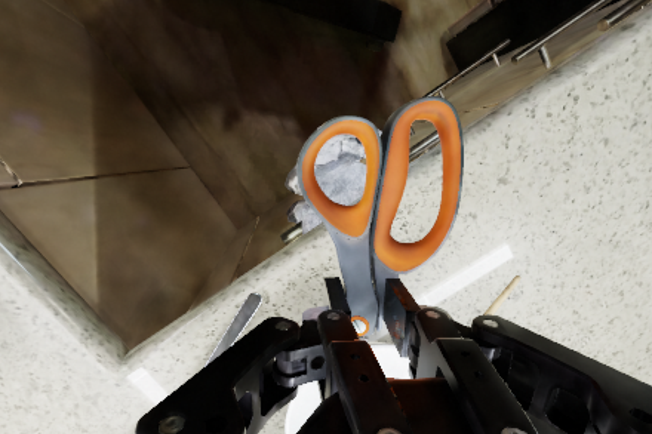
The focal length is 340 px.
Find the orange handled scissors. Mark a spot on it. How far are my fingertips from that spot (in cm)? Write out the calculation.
Where the fingertips would meet: at (362, 296), depth ≈ 17.0 cm
Orange handled scissors: at (362, 261), depth ≈ 15.9 cm
Forward = object depth − fingertip depth = 15.9 − 17.0 = -1.1 cm
Right of the fingertips ≈ -0.1 cm
Down from the fingertips ≈ -1.7 cm
Total distance = √(forward² + right² + down²) = √((-1.1)² + (-0.1)² + (-1.7)²) = 2.0 cm
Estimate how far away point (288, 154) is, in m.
1.073
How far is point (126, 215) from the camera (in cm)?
49.2
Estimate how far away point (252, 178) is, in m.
1.084
